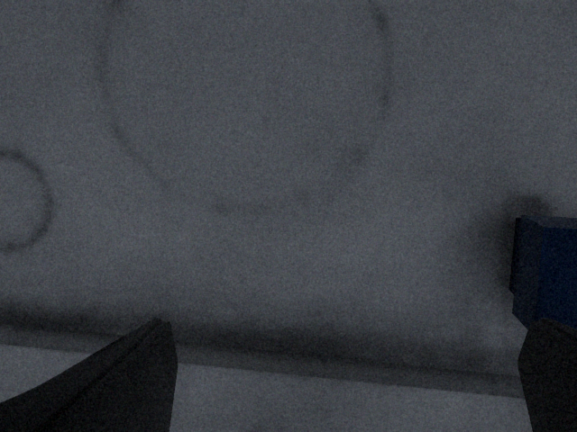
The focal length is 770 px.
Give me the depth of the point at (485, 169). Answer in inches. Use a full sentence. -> The point at (485, 169) sits 6.6 inches from the camera.
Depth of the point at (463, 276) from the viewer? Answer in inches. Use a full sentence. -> The camera is separated from the point at (463, 276) by 6.7 inches.
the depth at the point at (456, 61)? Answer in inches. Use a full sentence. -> In this image, the depth of the point at (456, 61) is roughly 6.4 inches.
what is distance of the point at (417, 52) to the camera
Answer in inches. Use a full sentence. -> The image puts the point at (417, 52) at a depth of 6.4 inches.
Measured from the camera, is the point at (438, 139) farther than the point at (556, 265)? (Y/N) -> Y
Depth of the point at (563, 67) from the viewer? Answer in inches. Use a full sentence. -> The range from the camera to the point at (563, 67) is 6.4 inches.
